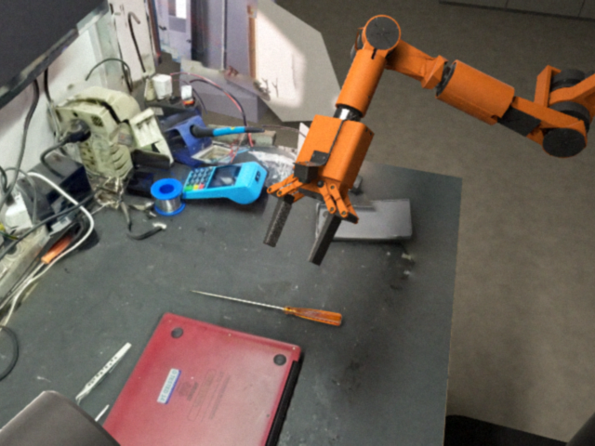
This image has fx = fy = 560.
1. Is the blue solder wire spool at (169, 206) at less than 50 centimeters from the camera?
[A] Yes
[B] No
[B] No
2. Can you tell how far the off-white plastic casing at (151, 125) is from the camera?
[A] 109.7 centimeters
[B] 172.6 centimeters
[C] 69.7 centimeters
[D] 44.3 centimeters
[A] 109.7 centimeters
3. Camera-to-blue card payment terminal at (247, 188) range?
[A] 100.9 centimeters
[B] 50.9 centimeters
[A] 100.9 centimeters
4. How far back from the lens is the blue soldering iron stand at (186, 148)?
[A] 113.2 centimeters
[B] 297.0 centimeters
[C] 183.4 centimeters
[A] 113.2 centimeters
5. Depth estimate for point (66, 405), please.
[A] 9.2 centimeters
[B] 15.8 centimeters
[B] 15.8 centimeters
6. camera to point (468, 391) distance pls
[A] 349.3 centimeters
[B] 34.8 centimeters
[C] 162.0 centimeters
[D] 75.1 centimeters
[C] 162.0 centimeters
